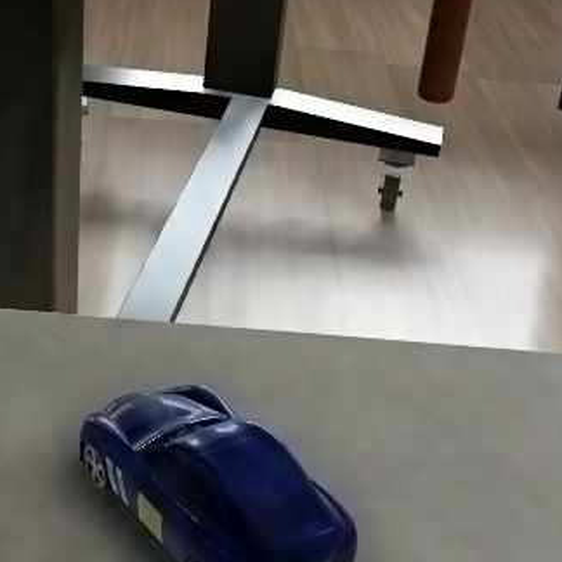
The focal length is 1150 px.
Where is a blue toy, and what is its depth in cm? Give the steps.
Position in the image: (231, 479)
Edge pixels: (159, 549), (282, 440)
Size in the image = √((282 − 159)² + (549 − 440)²) = 164 px
Real size ≈ 3.3 cm
Distance from the camera = focal length × real size / size in the image = 1150 × 3.3 / 164 = 23.1 cm
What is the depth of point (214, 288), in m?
1.52
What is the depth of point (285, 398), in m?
0.29
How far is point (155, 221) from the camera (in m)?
1.67
